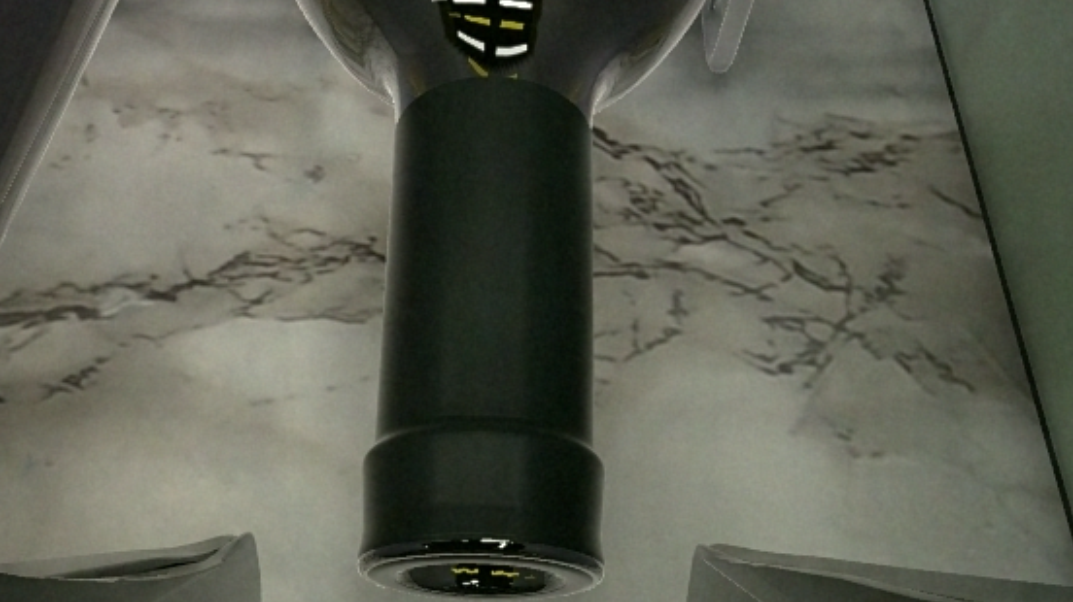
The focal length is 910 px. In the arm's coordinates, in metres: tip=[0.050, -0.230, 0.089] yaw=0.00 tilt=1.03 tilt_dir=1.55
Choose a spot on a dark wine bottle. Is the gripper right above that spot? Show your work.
Dark wine bottle: at (451, 63)
Spot straight below the gripper: (472, 542)
Gap right in the picture ≈ -0.003 m
Gap up in the picture ≈ 0.059 m
Picture right, in the arm's axes = (cos(yaw), sin(yaw)) = (cos(0.00), sin(0.00)) = (1.000, 0.000)
Picture up, in the arm's axes = (-sin(yaw), cos(yaw)) = (0.000, 1.000)
Move = gap right × picture right + gap up × picture up = -0.003 × (1.000, 0.000) + 0.059 × (0.000, 1.000) = (-0.003, 0.059) m
New position = tip + move = (0.050, -0.230) + (-0.003, 0.059) = (0.047, -0.171) m
Length of the move = √((-0.003)² + 0.059²) = 0.059 m
Lined up (within 0.02 m)? 0.059 ≥ 0.02, so no
